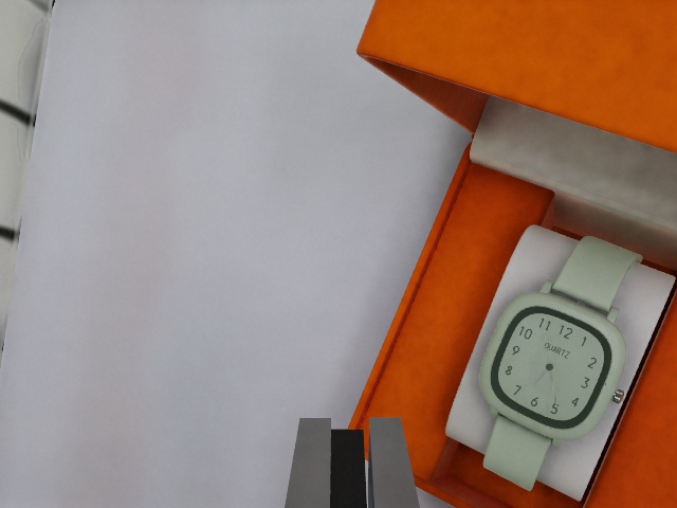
In camera coordinates, the point at <243, 138> has a depth of 12.6 in.
Along the camera's viewing axis, the point at <328, 394> is 11.7 in out.
From where the picture was taken, the pale green watch at pixel <572, 362> is about 8.3 in away.
Seen from the camera, the point at <673, 333> lies at a depth of 8.9 in.
